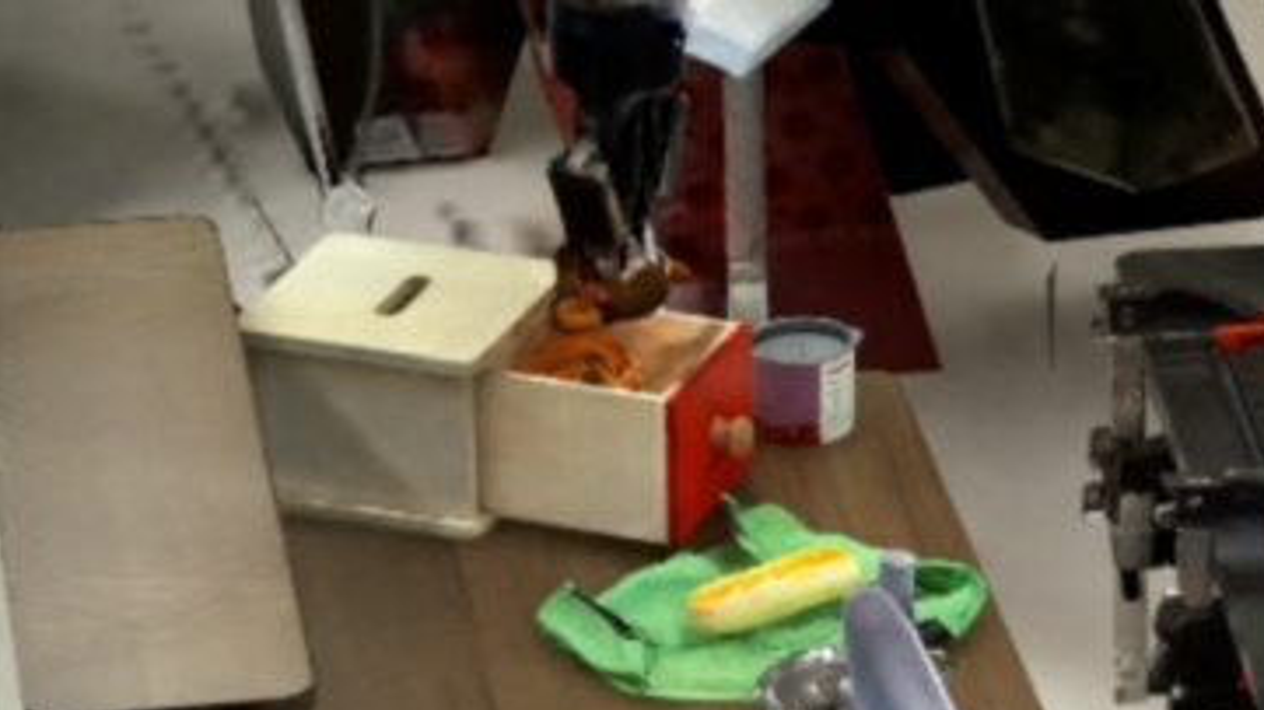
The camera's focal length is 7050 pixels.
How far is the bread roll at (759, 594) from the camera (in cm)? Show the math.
Physical span ≈ 10.0 cm
Edge pixels: (688, 618), (855, 563)
Apparent span = √((855 − 688)² + (618 − 563)²) = 176 px
Depth = focal length × physical span / apparent span = 7050 × 10.0 / 176 = 400.6 cm
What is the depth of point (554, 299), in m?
4.008
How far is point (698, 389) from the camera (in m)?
3.912
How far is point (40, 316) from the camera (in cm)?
390.6
